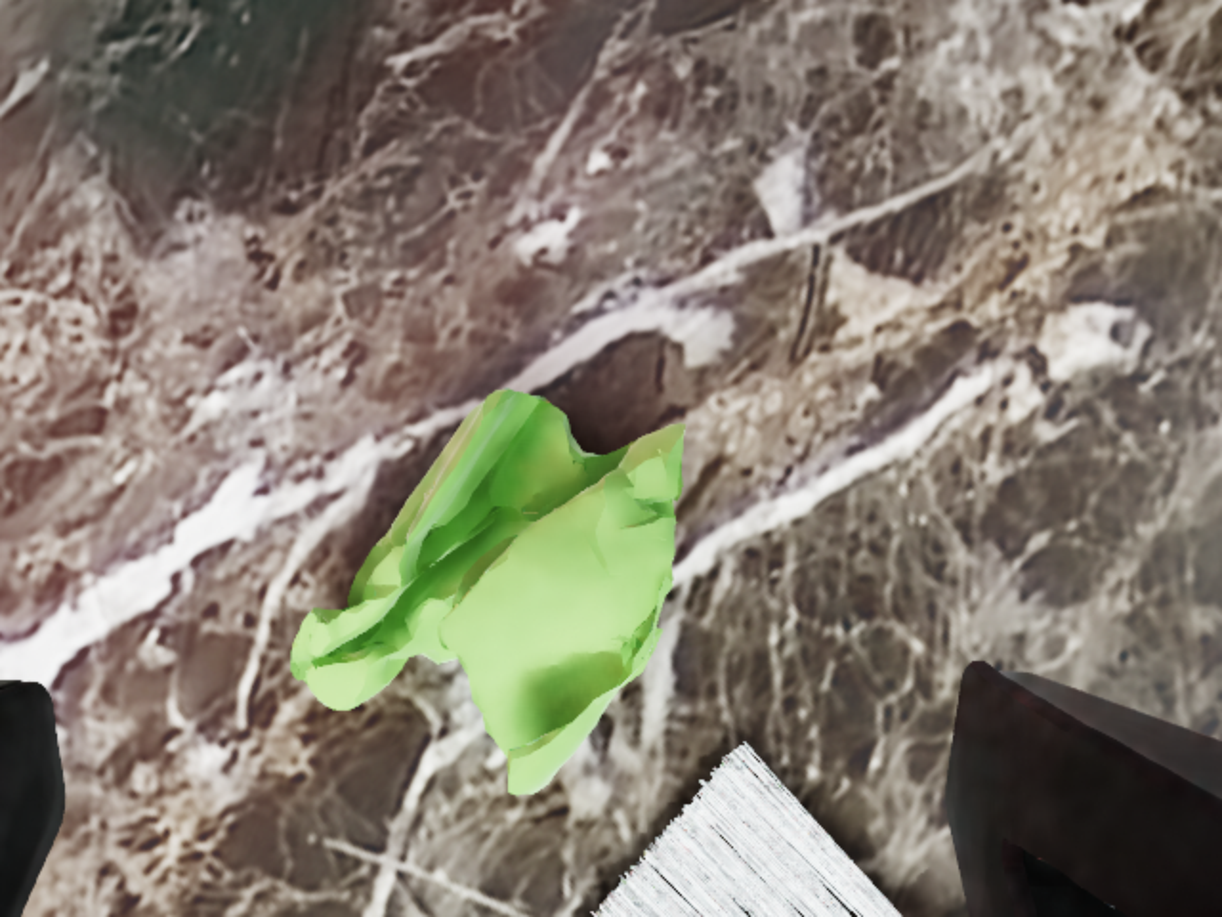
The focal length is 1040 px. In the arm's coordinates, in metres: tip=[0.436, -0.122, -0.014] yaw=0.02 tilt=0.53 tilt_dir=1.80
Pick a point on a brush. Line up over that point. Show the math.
Brush: pixel (737, 824)
Where the gripper would land: (572, 717)
Error right in the picture: about 0.022 m
Error up in the picture: about -0.016 m
Picture right, in the arm's axes = (cos(yaw), sin(yaw)) = (cos(0.02), sin(0.02)) = (1.000, 0.020)
Picture up, in the arm's axes = (-sin(yaw), cos(yaw)) = (-0.020, 1.000)
Move = error right * picture right + error up * picture up = 0.022 * (1.000, 0.020) + (-0.016) * (-0.020, 1.000) = (0.022, -0.016) m
Goal = tip + move = (0.436, -0.122) + (0.022, -0.016) = (0.458, -0.138) m
Distance to move = sqrt(0.022^2 + (-0.016)^2) = 0.027 m
Lined up before the move (within 0.02 m)? 0.027 >= 0.02, so no
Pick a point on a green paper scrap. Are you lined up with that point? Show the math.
Green paper scrap: pixel (529, 635)
Where the gripper would land: (572, 717)
Error right in the picture: about -0.005 m
Error up in the picture: about 0.011 m
Picture right, in the arm's axes = (cos(yaw), sin(yaw)) = (cos(0.02), sin(0.02)) = (1.000, 0.020)
Picture up, in the arm's axes = (-sin(yaw), cos(yaw)) = (-0.020, 1.000)
Move = error right * picture right + error up * picture up = -0.005 * (1.000, 0.020) + 0.011 * (-0.020, 1.000) = (-0.005, 0.011) m
Goal = tip + move = (0.436, -0.122) + (-0.005, 0.011) = (0.431, -0.111) m
Distance to move = sqrt((-0.005)^2 + 0.011^2) = 0.012 m
Lined up (within 0.02 m)? 0.012 < 0.02, so yes
